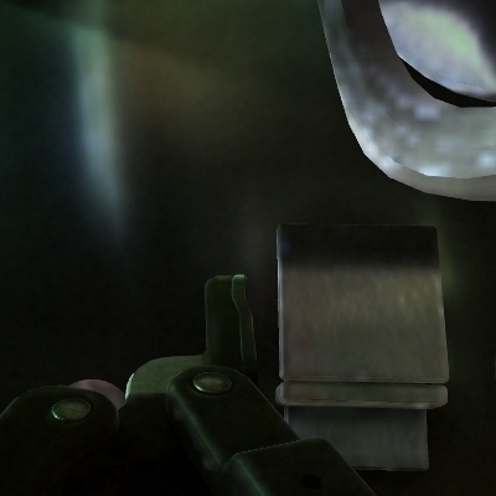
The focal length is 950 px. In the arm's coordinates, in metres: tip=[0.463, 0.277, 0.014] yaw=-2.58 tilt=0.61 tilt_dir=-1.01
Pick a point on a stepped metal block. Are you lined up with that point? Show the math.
Stepped metal block: at (372, 299)
Spot straight below the gripper: (353, 333)
Gap right in the picture ≈ 0.004 m
Gap up in the picture ≈ 0.007 m
Picture right, in the arm's axes = (cos(yaw), sin(yaw)) = (cos(-2.58), sin(-2.58)) = (-0.846, -0.533)
Picture up, in the arm's axes = (-sin(yaw), cos(yaw)) = (0.533, -0.846)
Move = gap right × picture right + gap up × picture up = 0.004 × (-0.846, -0.533) + 0.007 × (0.533, -0.846) = (0.000, -0.008) m
Goal = tip + move = (0.463, 0.277) + (0.000, -0.008) = (0.463, 0.269) m
Length of the move = √(0.000² + (-0.008)²) = 0.008 m
Lined up (within 0.02 m)? 0.008 < 0.02, so yes
